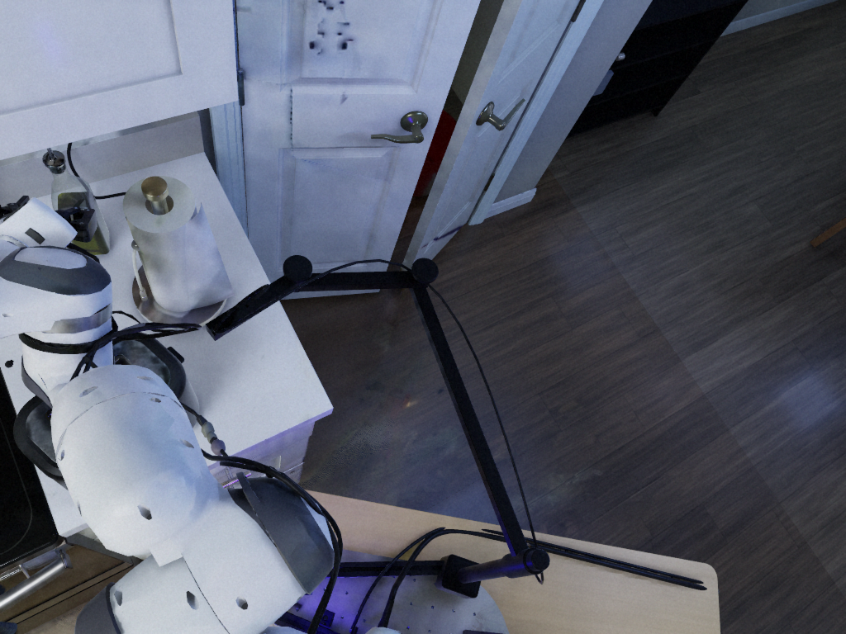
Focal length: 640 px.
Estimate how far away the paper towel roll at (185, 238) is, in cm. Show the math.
Real size ≈ 12.2 cm
Opposite edges: (138, 255), (211, 229)
Apparent size = √((211 - 138)² + (255 - 229)²) = 77 px
Depth = focal length × real size / apparent size = 640 × 12.2 / 77 = 101.4 cm
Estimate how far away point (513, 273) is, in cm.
250.9
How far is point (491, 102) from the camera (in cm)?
152.2
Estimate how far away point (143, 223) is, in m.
0.943
